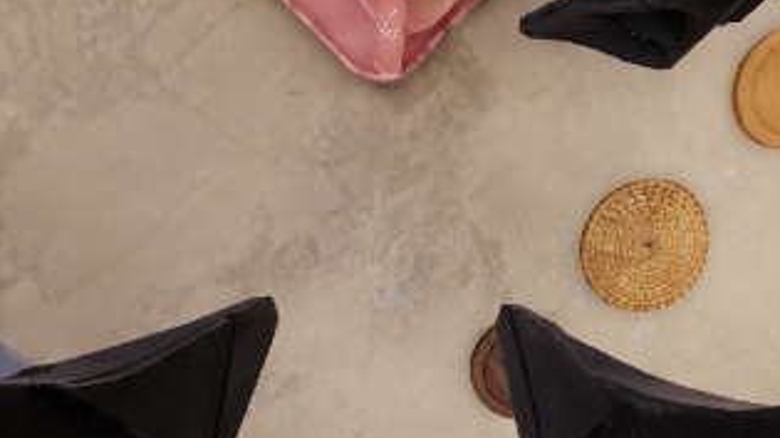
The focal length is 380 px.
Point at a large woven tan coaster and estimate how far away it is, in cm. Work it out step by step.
Location: (632, 238)
Endpoints: (645, 180), (645, 311)
Span in pixels = 311 - 180 = 131 px
True span ≈ 10.7 cm
Depth = focal length · true span / span in pixels = 380 · 10.7 / 131 = 31.0 cm
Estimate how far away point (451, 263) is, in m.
0.30
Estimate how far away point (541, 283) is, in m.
0.31
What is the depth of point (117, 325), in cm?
28.5
